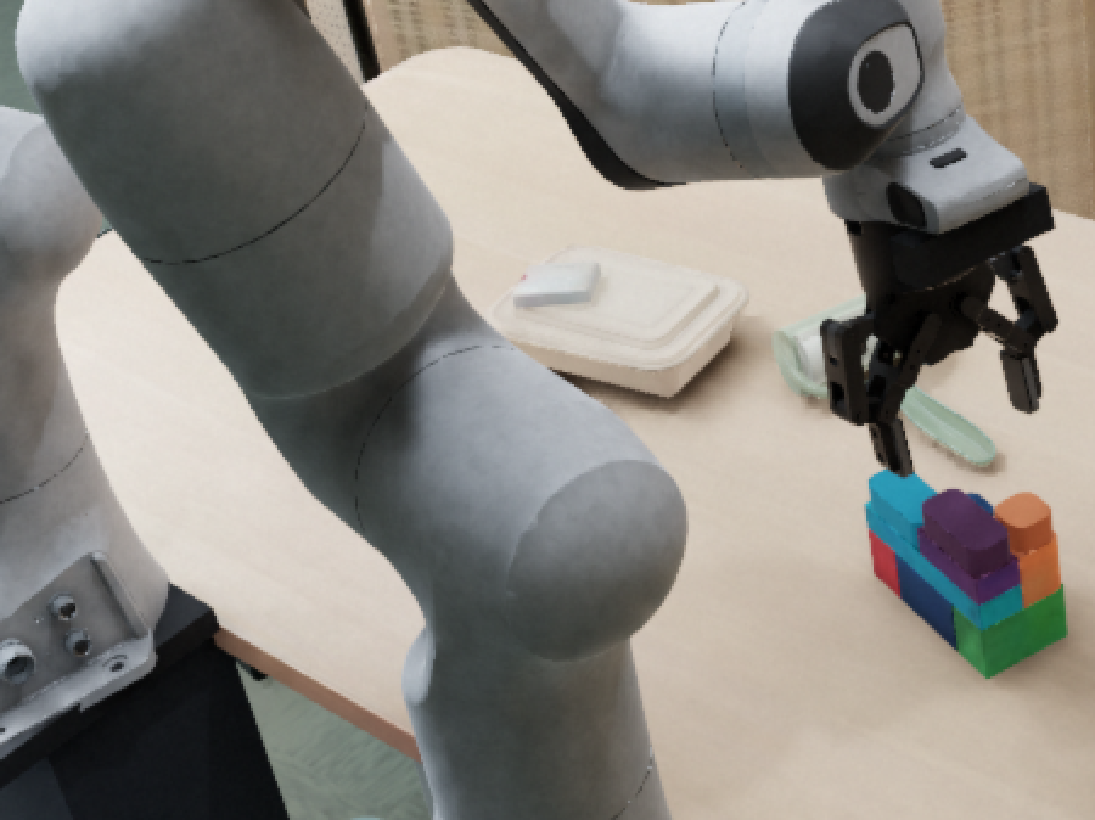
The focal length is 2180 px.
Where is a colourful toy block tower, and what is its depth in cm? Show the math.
Pixel: (950, 568)
Endpoints: (957, 489), (978, 671)
Apparent size = sqrt((978 - 957)**2 + (671 - 489)**2) = 183 px
Physical size ~ 11.1 cm
Distance = focal length * physical size / apparent size = 2180 * 11.1 / 183 = 132.2 cm
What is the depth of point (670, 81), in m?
1.122
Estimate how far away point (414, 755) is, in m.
1.347
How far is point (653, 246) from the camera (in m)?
1.798
